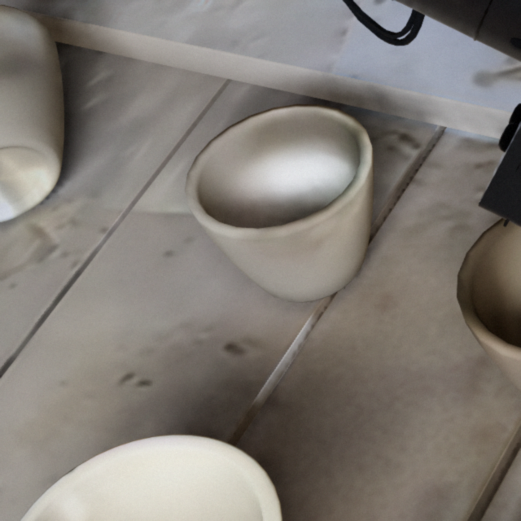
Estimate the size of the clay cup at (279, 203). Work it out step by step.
Actual span ≈ 5.6 cm
Edges: (279, 106), (279, 298)
Span in the image = 298 - 106 = 192 px
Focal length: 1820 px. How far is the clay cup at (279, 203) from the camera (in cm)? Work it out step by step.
Distance from the camera = focal length * actual span / span in the image = 1820 * 5.6 / 192 = 53.1 cm
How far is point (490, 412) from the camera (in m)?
0.479
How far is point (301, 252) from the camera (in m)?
0.500
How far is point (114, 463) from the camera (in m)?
0.436
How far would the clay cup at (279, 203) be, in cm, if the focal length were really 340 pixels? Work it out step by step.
Distance from the camera = focal length * actual span / span in the image = 340 * 5.6 / 192 = 9.9 cm
